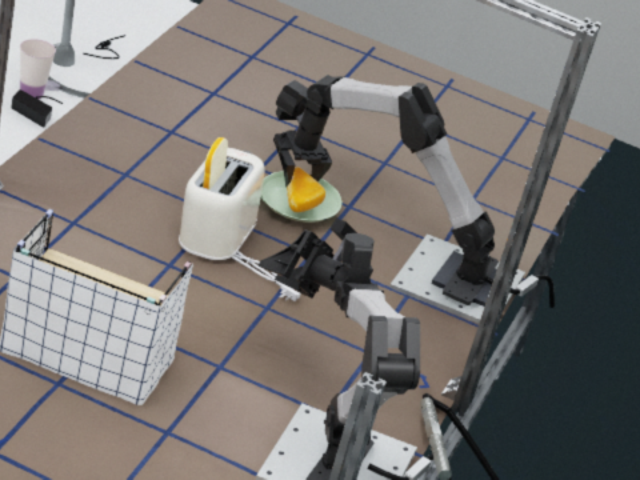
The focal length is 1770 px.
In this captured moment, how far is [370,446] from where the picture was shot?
3465mm

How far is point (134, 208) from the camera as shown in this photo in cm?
399.0

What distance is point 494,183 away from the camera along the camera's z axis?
173.17 inches

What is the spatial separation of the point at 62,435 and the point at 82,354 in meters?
0.176

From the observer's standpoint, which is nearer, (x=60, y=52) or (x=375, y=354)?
(x=375, y=354)

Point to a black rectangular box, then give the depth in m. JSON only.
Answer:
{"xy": [36, 107], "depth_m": 4.330}

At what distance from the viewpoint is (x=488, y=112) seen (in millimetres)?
4679

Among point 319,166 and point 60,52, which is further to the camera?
point 60,52

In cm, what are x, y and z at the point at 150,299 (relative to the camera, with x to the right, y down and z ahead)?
(-31.8, 11.1, 332.5)

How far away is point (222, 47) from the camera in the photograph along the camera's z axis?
15.292 ft

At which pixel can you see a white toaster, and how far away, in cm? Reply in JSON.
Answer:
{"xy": [228, 208], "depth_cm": 380.3}

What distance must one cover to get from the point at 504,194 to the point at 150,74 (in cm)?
94.1

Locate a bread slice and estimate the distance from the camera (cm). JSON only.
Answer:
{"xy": [218, 150], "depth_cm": 382.1}

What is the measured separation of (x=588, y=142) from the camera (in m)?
4.664

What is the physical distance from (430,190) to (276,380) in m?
0.888

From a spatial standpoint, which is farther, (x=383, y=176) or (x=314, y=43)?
(x=314, y=43)

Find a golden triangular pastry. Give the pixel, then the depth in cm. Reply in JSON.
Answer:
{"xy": [302, 190], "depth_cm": 407.7}

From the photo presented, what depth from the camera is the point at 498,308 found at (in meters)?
3.520

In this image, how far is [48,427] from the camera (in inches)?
132.21

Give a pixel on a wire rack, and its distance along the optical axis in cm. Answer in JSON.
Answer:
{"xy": [124, 318], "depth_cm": 336.2}

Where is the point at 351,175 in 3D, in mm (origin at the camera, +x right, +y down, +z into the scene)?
(76, -156, 4291)

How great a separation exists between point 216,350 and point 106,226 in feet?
1.483

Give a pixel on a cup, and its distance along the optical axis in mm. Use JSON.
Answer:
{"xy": [31, 56], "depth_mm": 4330}
